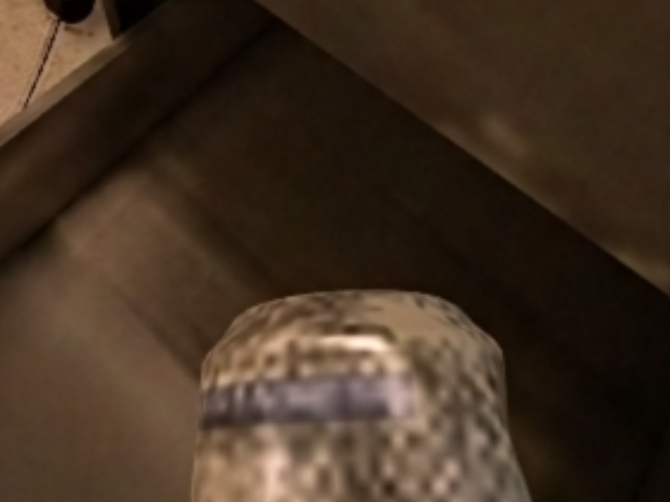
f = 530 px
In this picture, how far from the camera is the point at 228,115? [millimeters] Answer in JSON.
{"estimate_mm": 489}
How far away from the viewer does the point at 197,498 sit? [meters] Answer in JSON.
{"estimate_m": 0.081}
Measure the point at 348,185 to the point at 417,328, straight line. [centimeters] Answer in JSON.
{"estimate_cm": 41.9}
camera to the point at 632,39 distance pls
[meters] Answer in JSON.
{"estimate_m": 0.147}
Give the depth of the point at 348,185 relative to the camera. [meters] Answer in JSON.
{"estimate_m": 0.490}
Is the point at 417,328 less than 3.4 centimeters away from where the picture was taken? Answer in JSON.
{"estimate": false}
